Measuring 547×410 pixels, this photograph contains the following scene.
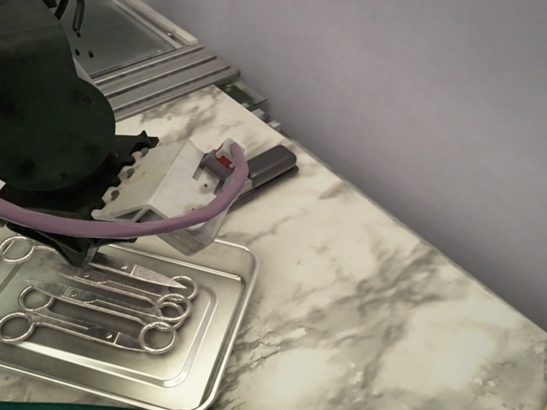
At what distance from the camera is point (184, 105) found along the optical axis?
619 millimetres

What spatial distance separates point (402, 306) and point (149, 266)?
221 mm

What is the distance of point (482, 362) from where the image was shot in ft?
1.342

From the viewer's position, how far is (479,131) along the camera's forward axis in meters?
0.460

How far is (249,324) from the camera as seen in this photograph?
41.7 centimetres

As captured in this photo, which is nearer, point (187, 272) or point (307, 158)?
point (187, 272)

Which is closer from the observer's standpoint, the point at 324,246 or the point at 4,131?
the point at 4,131

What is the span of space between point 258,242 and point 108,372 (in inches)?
6.72

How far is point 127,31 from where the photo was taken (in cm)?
72.6

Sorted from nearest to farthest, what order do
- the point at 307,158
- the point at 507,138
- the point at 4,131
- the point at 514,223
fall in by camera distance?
the point at 4,131 < the point at 507,138 < the point at 514,223 < the point at 307,158

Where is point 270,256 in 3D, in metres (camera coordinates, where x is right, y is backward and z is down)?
(-0.002, -0.469, 0.046)

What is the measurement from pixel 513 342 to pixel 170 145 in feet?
1.045

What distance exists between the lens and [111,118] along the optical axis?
0.235m

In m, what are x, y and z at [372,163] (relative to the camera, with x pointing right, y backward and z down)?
(0.111, -0.581, -0.047)

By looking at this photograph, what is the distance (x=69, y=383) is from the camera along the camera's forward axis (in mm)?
339

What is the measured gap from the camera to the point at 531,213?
1.492 ft

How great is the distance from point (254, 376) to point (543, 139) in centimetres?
29.9
